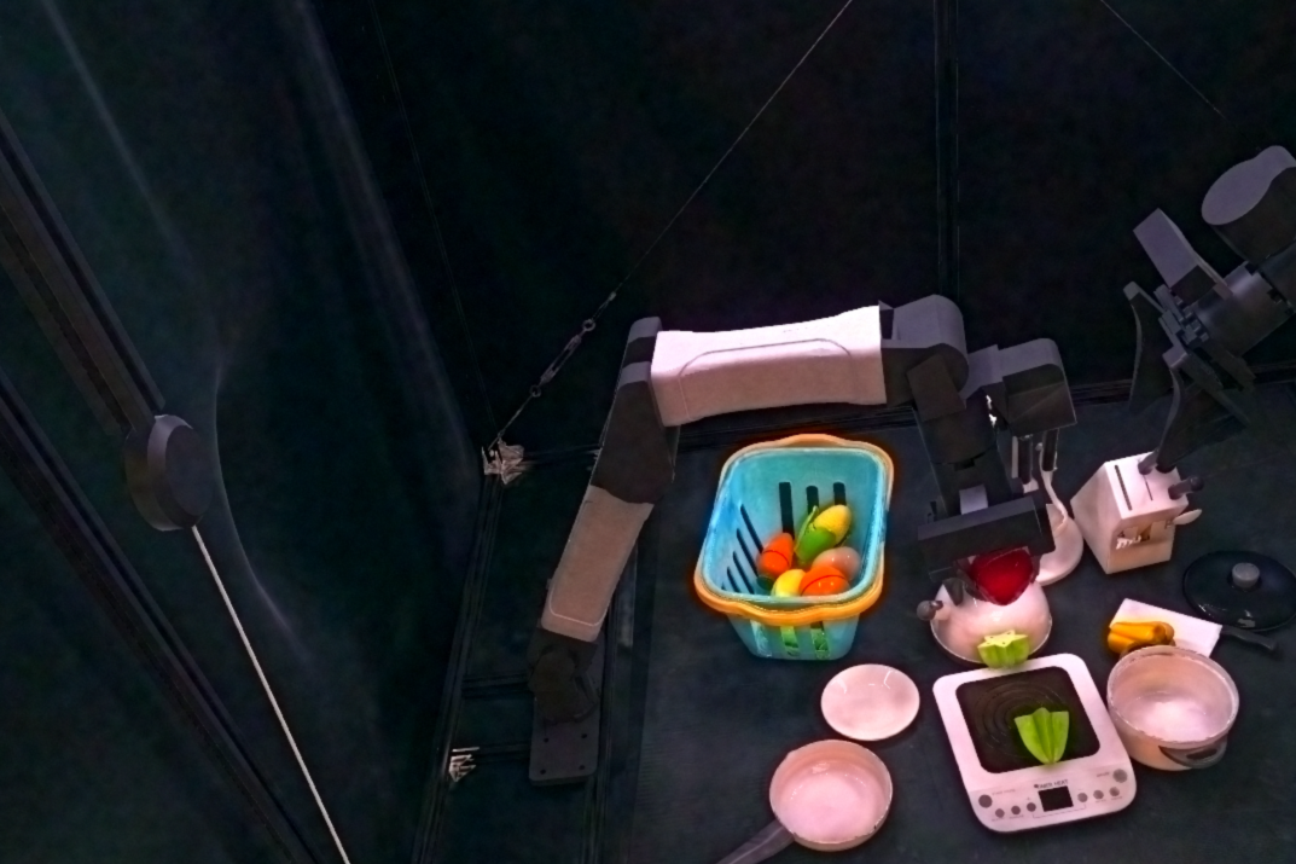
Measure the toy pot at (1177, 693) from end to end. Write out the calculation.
Real span ≈ 11.4 cm
Opposite edges: (1106, 687), (1230, 727)
Apparent span = √((1230 − 1106)² + (727 − 687)²) = 130 px
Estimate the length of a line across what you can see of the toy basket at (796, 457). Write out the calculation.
Real span ≈ 18.6 cm
Opposite edges: (706, 536), (883, 555)
Apparent span = √((883 − 706)² + (555 − 536)²) = 178 px
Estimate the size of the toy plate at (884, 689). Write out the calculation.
Real span ≈ 9.9 cm
Opposite edges: (821, 702), (919, 702)
Apparent span = 919 − 821 = 98 px
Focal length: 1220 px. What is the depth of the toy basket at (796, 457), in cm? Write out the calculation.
Distance = focal length × real span / apparent span = 1220 × 18.6 / 178 = 127.5 cm
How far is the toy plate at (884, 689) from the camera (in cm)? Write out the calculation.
Distance = focal length × real span / apparent span = 1220 × 9.9 / 98 = 123.2 cm
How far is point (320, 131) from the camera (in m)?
1.132
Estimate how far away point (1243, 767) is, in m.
1.138
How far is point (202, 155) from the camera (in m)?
0.928
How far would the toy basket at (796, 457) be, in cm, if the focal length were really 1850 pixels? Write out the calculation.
Distance = focal length × real span / apparent span = 1850 × 18.6 / 178 = 193.3 cm
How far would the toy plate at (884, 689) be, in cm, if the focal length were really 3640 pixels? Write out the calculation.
Distance = focal length × real span / apparent span = 3640 × 9.9 / 98 = 367.7 cm
